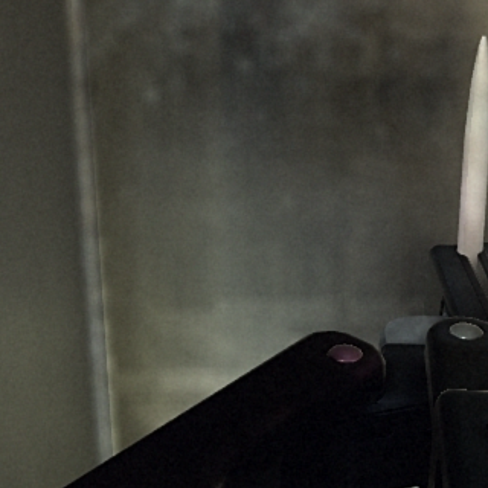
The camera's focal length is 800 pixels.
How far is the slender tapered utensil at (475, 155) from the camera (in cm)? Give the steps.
Actual size ≈ 4.2 cm
Endpoints: (469, 259), (484, 36)
Apparent size = √((484 - 469)² + (259 - 36)²) = 224 px
Depth = focal length · actual size / apparent size = 800 · 4.2 / 224 = 15.0 cm
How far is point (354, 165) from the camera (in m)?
0.215
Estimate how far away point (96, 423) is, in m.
0.244
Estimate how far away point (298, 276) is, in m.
0.227
